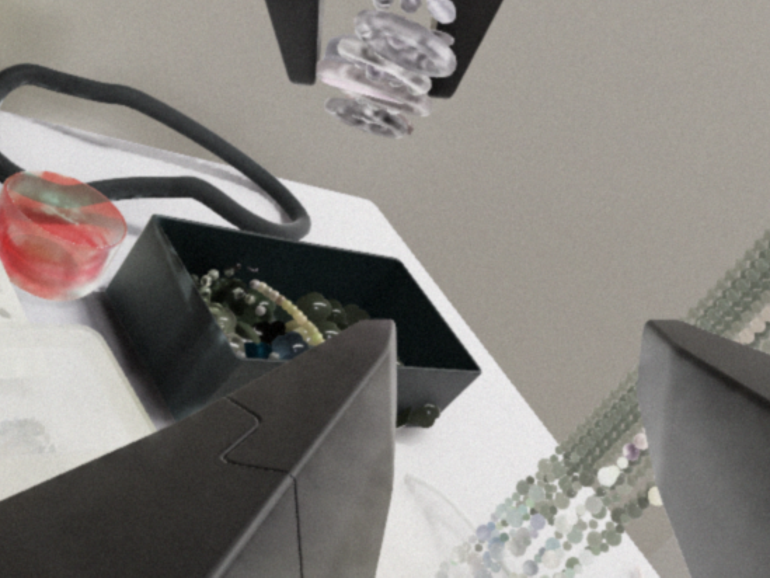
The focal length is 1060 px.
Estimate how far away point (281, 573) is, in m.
0.067
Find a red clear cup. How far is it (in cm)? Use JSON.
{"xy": [65, 249], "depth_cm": 35.2}
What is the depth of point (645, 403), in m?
0.120
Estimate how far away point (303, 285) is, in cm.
45.1
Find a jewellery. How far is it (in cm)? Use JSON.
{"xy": [387, 55], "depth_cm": 13.4}
